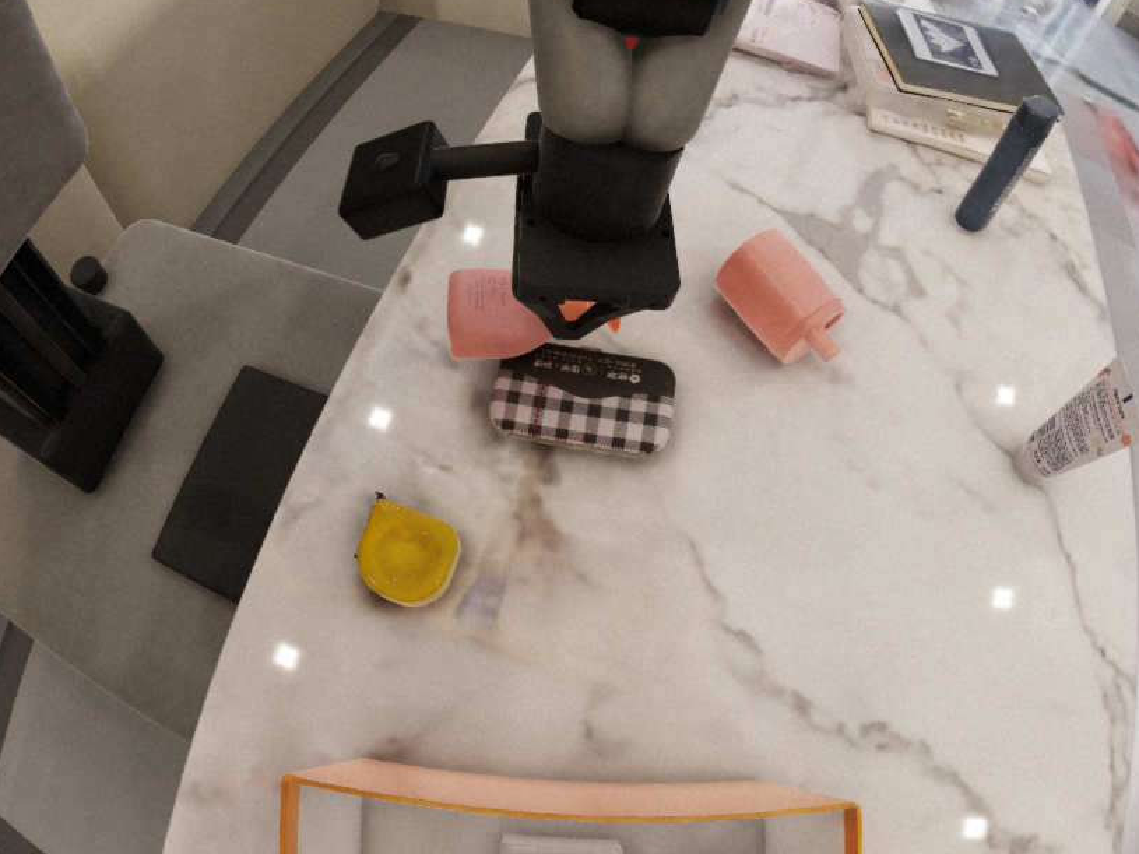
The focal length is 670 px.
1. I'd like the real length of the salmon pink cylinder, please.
That's around 8.8 centimetres.
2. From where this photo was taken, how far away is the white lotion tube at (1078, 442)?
Approximately 36.3 centimetres.
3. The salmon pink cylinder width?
Close to 5.4 centimetres.
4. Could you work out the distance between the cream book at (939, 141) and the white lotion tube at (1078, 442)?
It comes to 32.0 centimetres.
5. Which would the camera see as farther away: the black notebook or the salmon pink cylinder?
The black notebook lies farther out.
